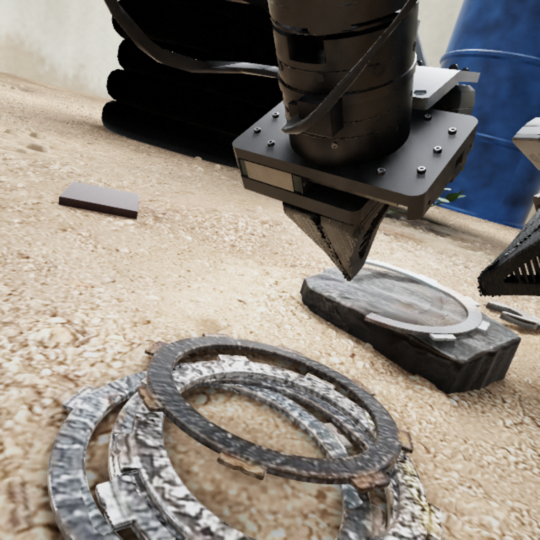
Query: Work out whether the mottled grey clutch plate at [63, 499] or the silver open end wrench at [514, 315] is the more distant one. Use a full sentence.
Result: Seen from the camera, of the mottled grey clutch plate at [63, 499] and the silver open end wrench at [514, 315] the further one is the silver open end wrench.
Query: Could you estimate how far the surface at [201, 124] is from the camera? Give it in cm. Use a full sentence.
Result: Looking through the camera, the surface at [201, 124] is about 105.1 centimeters away.
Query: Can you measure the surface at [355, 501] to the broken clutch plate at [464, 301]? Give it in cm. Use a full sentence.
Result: The direct distance between the surface at [355, 501] and the broken clutch plate at [464, 301] works out to 21.6 centimeters.
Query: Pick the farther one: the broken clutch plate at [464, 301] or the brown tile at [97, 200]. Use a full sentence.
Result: As for the broken clutch plate at [464, 301] and the brown tile at [97, 200], the farther away is the brown tile.
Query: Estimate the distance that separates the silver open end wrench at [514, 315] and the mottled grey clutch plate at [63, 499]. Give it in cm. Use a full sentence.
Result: In the real scene, the silver open end wrench at [514, 315] and the mottled grey clutch plate at [63, 499] are separated by 41.5 centimeters, point to point.
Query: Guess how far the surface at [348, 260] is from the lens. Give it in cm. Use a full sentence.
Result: The range from the camera to the surface at [348, 260] is 24.6 centimeters.
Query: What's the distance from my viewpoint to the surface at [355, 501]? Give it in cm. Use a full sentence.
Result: Looking through the camera, the surface at [355, 501] is about 15.7 centimeters away.
